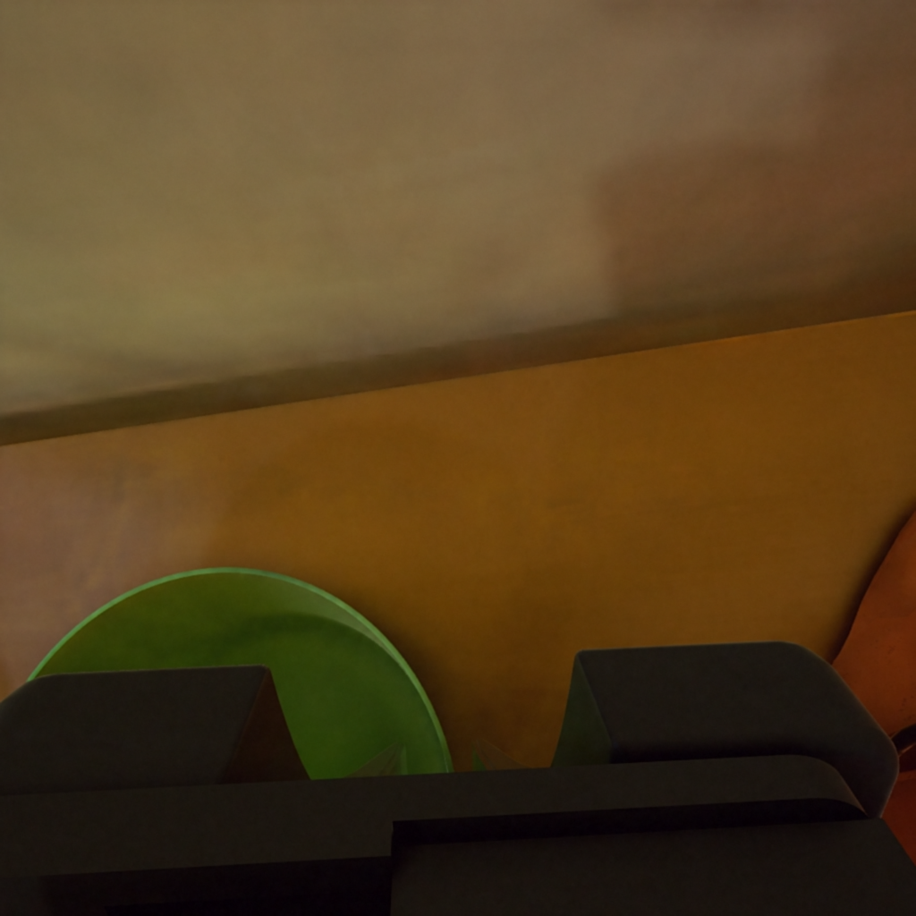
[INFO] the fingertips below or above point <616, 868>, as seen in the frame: Above.
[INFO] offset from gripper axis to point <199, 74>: 46 millimetres left, 143 millimetres up.
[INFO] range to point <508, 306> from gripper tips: 151 millimetres.
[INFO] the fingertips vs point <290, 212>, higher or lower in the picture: Lower.
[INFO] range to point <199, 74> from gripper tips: 158 millimetres.
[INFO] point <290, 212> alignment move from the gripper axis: 37 millimetres left, 115 millimetres up.
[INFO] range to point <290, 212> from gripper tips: 144 millimetres.
